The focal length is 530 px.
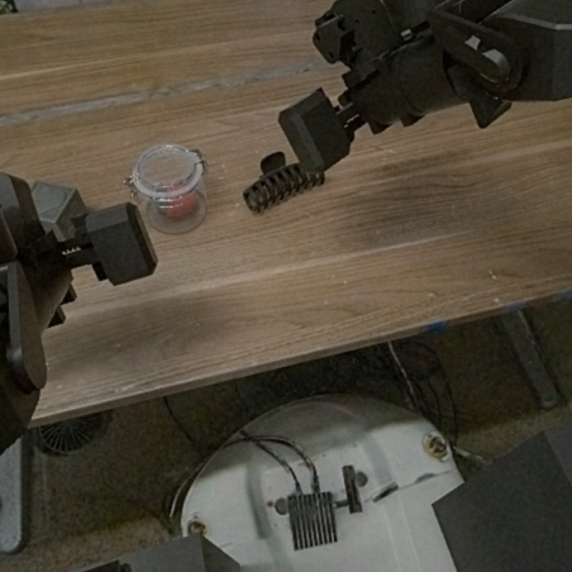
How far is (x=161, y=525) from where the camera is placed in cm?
128.8

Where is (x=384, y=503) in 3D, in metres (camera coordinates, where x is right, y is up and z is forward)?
(0.186, -0.410, 1.003)

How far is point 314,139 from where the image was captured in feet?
1.451

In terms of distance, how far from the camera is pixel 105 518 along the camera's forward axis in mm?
1297

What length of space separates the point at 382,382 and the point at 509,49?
123.2cm

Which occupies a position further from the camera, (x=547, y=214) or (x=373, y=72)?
(x=547, y=214)

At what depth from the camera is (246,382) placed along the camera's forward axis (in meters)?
1.470

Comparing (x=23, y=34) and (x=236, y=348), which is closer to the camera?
(x=236, y=348)

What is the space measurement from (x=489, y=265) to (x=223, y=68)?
51.1 centimetres

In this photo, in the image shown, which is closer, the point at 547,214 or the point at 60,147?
the point at 547,214

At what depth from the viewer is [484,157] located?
0.740m

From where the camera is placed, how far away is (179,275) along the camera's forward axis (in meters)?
0.642

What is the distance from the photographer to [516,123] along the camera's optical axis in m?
0.775

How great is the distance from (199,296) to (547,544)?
484 mm

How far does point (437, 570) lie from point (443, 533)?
6.0 centimetres

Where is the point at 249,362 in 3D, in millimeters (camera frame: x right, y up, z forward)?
(-39, -84, 584)

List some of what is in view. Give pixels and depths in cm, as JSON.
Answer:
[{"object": "clear hinged jar", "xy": [170, 196], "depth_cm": 60.7}]

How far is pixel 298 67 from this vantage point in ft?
2.752
